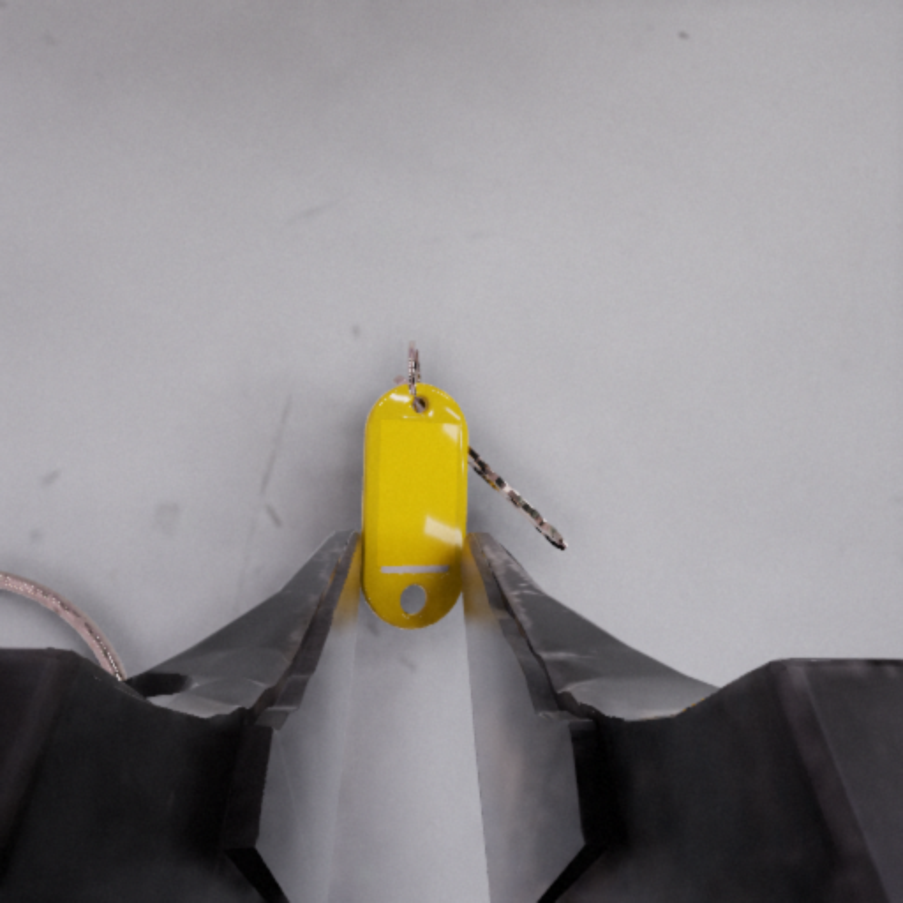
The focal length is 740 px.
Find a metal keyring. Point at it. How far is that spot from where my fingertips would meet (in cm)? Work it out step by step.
Where the fingertips would meet: at (414, 526), depth ~ 13.9 cm
Metal keyring: at (96, 642), depth ~ 15.8 cm
Forward = object depth - fingertip depth = 15.8 - 13.9 = 1.9 cm
Right of the fingertips ~ -6.9 cm
Down from the fingertips ~ 2.7 cm
Straight-line distance = sqrt(forward**2 + right**2 + down**2) = sqrt(1.9**2 + (-6.9)**2 + 2.7**2) = 7.6 cm
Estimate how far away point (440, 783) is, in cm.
16.6
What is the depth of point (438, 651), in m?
0.169
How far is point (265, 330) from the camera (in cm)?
17.6
